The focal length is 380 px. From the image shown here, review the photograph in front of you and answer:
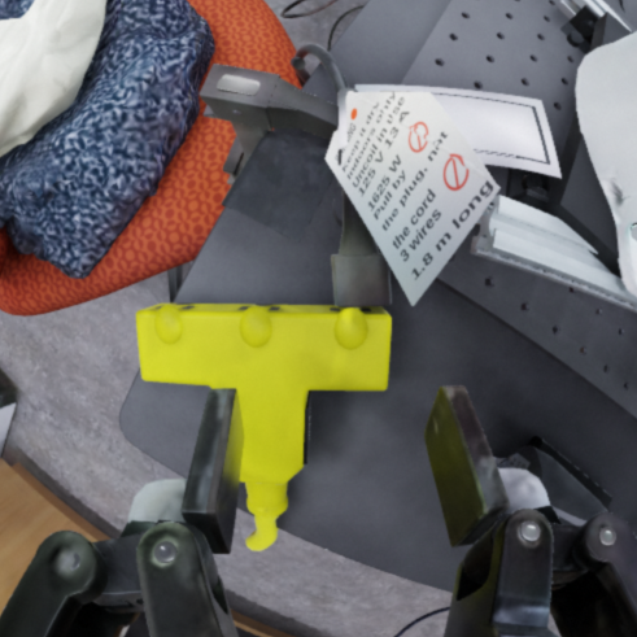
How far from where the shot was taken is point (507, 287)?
18.0 centimetres

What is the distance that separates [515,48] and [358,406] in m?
0.238

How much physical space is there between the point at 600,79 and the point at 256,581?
1294 millimetres

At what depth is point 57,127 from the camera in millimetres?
330

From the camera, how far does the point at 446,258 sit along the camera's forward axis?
9.9cm

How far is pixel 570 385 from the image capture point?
195 millimetres

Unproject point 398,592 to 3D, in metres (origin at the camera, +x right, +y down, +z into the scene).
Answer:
(0.268, 0.878, 0.984)

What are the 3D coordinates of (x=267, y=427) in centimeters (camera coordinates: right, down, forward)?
(-2.1, 4.7, 15.7)

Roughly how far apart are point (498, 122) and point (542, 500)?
15.5 cm

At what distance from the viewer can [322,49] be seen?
0.512ft

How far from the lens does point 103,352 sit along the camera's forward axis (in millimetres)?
920

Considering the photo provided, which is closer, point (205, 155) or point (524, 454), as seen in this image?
point (524, 454)

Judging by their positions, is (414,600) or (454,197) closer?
(454,197)

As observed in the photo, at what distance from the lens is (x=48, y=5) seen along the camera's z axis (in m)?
0.221

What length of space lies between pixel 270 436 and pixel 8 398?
3.800ft

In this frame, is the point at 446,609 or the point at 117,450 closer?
the point at 446,609

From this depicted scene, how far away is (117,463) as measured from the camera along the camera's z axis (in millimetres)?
935

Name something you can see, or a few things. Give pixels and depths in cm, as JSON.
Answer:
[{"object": "white warning tag", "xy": [417, 175], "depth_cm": 10.7}, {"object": "yellow power strip", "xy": [315, 352], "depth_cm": 15.0}, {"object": "dark grey clamp", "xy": [249, 113], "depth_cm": 14.7}, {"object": "cream white cloth", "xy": [31, 56], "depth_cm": 23.1}]
